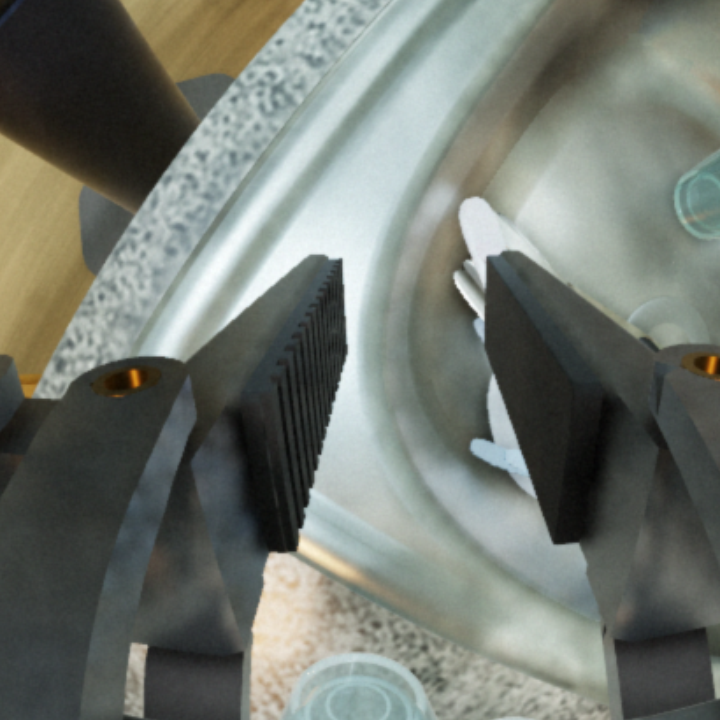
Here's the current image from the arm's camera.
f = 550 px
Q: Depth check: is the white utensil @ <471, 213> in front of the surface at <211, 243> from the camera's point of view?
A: No.
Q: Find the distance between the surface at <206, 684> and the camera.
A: I'd estimate 1.7 inches.
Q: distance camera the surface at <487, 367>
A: The camera is 14.5 inches from the surface at <487, 367>.
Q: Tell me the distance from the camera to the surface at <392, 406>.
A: It's 8.4 inches away.
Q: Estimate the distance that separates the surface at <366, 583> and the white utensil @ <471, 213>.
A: The distance is about 9.2 inches.
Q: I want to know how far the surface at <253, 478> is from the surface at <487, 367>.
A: Roughly 12.9 inches in a straight line.
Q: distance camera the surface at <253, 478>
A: Somewhere near 2.2 inches.
